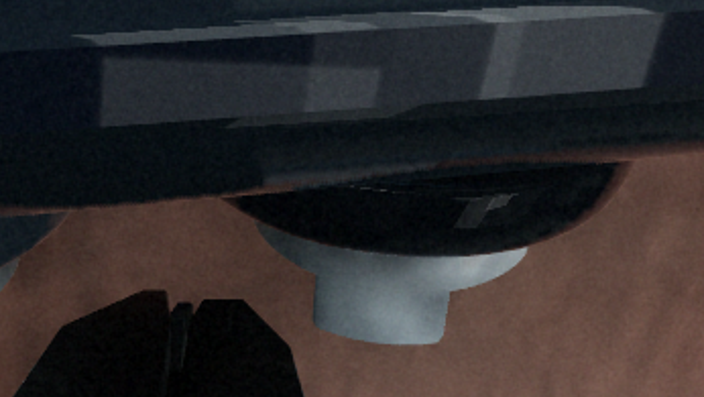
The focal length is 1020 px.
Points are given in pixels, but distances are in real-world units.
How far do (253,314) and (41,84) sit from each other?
38 mm

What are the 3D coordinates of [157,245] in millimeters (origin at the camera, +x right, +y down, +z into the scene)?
(-22, 5, 113)

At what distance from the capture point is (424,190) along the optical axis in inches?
2.90

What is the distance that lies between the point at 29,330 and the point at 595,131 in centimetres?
7.1

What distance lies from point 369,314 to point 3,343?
0.048 meters

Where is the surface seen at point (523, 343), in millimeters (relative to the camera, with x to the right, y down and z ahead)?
(23, 19, 136)

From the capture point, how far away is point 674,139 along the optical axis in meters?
0.073

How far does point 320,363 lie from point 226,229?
0.080 ft

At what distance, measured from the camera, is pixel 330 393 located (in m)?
0.131

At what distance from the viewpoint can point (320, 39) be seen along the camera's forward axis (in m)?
0.060

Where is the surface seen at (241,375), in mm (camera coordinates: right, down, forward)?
(-9, 14, 82)

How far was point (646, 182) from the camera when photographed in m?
0.128

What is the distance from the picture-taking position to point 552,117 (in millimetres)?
68

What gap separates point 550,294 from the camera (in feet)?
0.436

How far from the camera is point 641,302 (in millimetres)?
138

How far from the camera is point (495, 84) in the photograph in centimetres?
6.5
